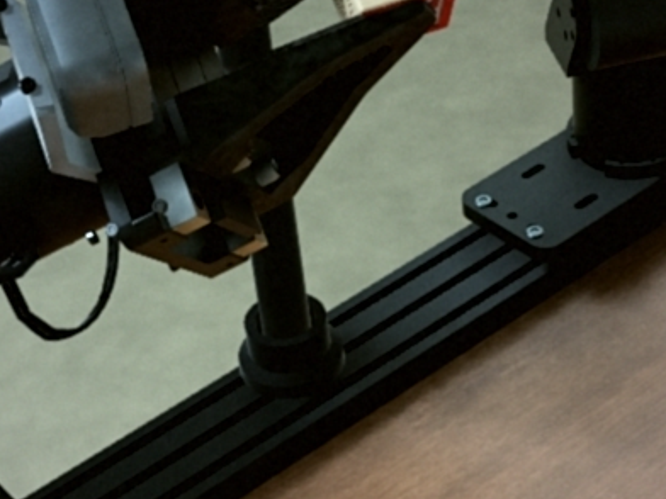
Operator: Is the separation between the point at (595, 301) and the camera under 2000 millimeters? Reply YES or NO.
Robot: YES
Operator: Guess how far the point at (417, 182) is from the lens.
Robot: roughly 2316 millimeters
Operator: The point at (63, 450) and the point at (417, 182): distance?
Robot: roughly 589 millimeters
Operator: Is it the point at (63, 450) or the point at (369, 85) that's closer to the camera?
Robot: the point at (369, 85)
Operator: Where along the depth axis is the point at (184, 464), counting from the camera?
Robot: roughly 892 millimeters
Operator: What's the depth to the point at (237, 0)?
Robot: roughly 550 millimeters
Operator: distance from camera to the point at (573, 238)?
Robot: roughly 964 millimeters
